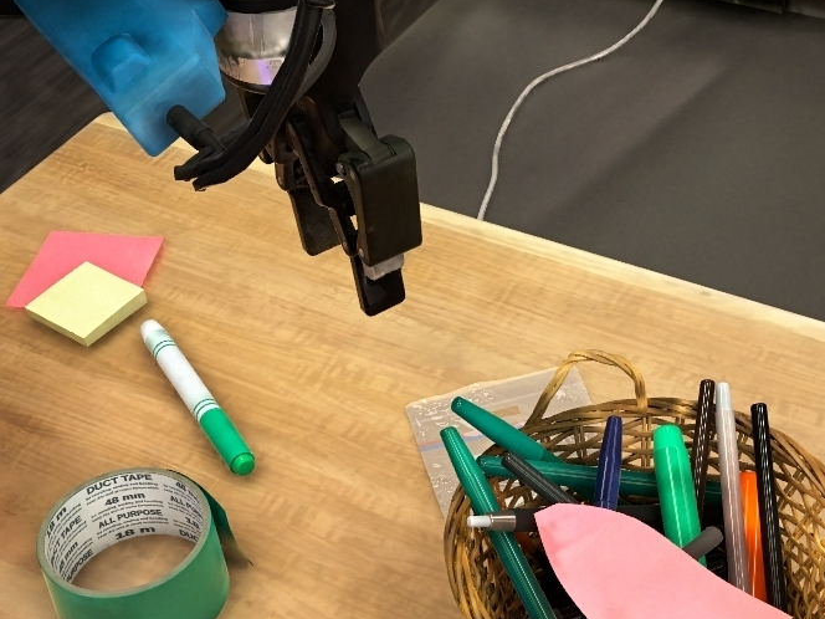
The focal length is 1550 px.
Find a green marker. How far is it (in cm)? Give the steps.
Position in the image: (665, 451)
Edge pixels: (657, 488), (693, 483)
Size in the image = √((693 − 657)² + (488 − 483)²) = 36 px
True size ≈ 1.6 cm
Distance from the camera = focal length × true size ÷ size in the image = 1550 × 1.6 ÷ 36 = 68.9 cm
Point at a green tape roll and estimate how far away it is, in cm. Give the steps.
Position in the image: (182, 502)
Edge pixels: (54, 605), (225, 515)
Size in the image = √((225 − 54)² + (605 − 515)²) = 193 px
True size ≈ 9.0 cm
Distance from the camera = focal length × true size ÷ size in the image = 1550 × 9.0 ÷ 193 = 72.3 cm
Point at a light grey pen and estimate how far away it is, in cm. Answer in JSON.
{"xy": [724, 430], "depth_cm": 67.9}
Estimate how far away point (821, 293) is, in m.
2.448
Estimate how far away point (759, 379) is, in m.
0.874
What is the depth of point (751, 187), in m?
2.672
